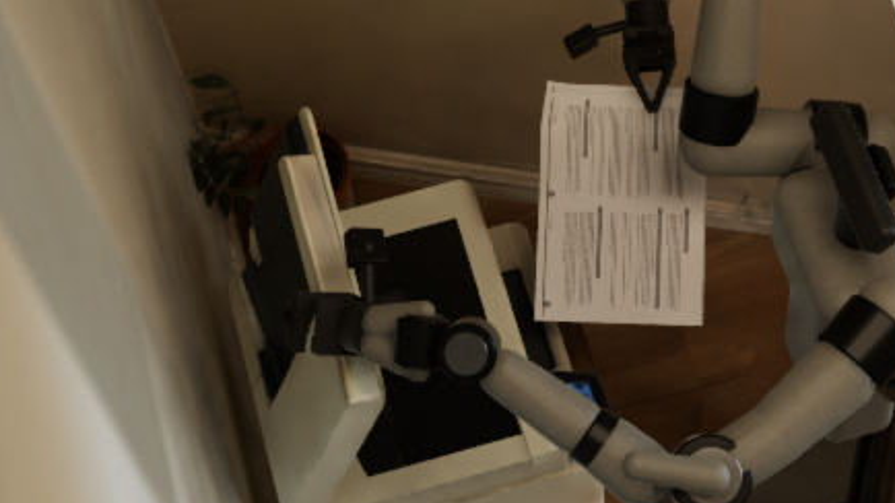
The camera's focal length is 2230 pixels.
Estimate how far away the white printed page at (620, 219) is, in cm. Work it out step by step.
True size ≈ 29.4 cm
Edge pixels: (617, 323), (625, 95)
Size in the image = √((625 - 617)² + (323 - 95)²) = 228 px
Depth = focal length · true size / size in the image = 2230 · 29.4 / 228 = 287.6 cm
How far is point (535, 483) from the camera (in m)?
2.815
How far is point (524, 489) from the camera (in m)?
2.822
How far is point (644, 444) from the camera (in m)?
2.331
